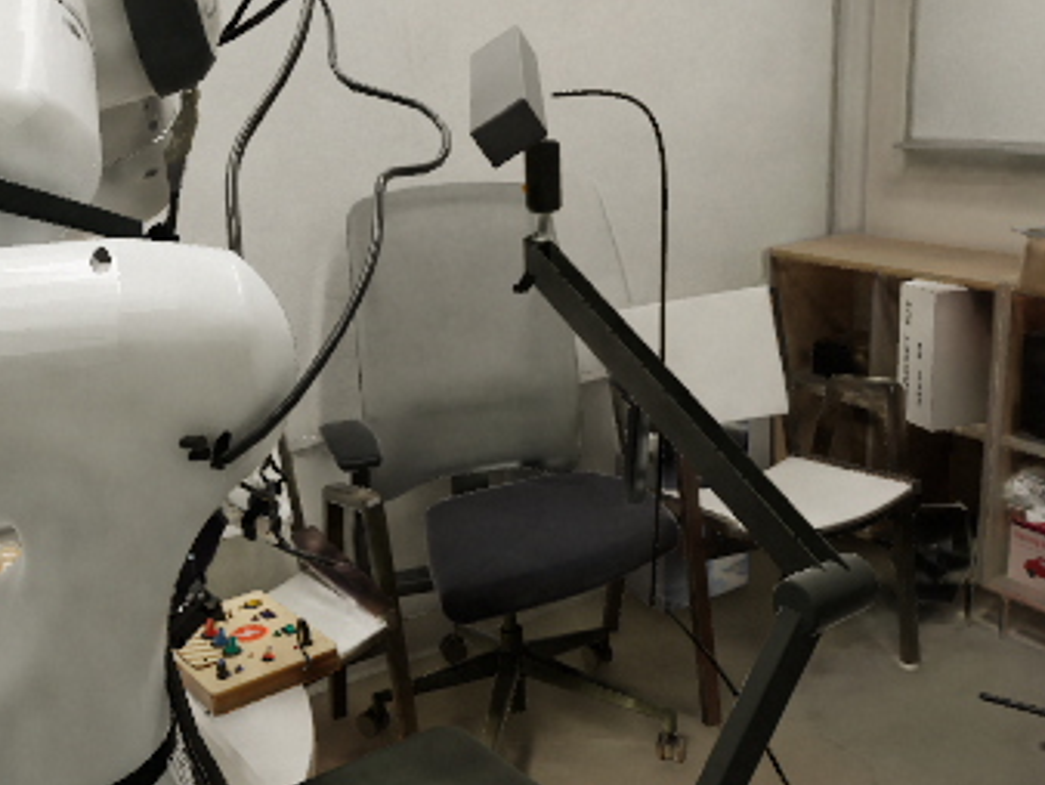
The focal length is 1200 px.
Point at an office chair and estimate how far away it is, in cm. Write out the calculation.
Pixel: (434, 344)
Endpoints: (453, 182), (519, 713)
Apparent size = √((519 - 453)² + (713 - 182)²) = 535 px
True size ≈ 110.8 cm
Distance from the camera = focal length × true size / apparent size = 1200 × 110.8 / 535 = 248.5 cm
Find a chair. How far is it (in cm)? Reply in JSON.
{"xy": [820, 489], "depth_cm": 263.7}
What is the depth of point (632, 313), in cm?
274.4
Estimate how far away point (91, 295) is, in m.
0.452
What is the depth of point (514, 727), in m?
2.539
